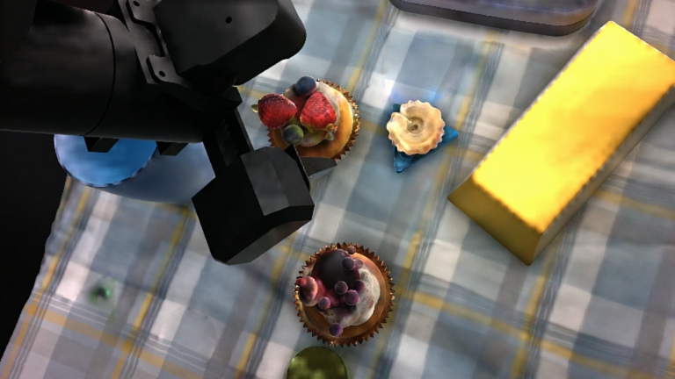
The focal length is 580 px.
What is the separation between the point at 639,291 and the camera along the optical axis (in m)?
0.38

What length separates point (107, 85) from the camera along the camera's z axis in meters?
0.24

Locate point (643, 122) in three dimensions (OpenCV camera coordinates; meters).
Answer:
(0.195, -0.043, 0.367)

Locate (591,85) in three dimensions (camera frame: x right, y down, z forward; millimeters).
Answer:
(163, -67, 370)

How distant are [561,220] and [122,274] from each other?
1.068 feet

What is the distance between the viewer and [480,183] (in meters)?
0.37

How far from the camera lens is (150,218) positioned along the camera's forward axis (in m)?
0.46

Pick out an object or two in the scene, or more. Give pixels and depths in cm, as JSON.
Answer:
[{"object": "round scalloped pastry", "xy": [425, 123], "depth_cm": 41.6}, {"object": "blue triangle block", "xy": [402, 164], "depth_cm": 42.2}, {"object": "berry topped cupcake", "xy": [326, 286], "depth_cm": 35.8}, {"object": "strawberry cupcake", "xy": [317, 122], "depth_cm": 38.0}, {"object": "gold bar", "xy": [601, 103], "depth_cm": 36.6}]

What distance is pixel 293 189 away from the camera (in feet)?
0.92

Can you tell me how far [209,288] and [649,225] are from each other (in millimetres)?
314

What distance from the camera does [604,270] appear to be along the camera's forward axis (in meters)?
0.39

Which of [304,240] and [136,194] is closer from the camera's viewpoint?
[136,194]

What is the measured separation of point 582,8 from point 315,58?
198mm

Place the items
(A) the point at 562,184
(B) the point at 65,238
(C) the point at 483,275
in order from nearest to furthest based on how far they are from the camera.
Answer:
1. (A) the point at 562,184
2. (C) the point at 483,275
3. (B) the point at 65,238

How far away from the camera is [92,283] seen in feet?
1.49

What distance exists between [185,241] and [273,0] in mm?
249

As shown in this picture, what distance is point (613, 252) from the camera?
0.39m

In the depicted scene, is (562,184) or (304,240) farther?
(304,240)
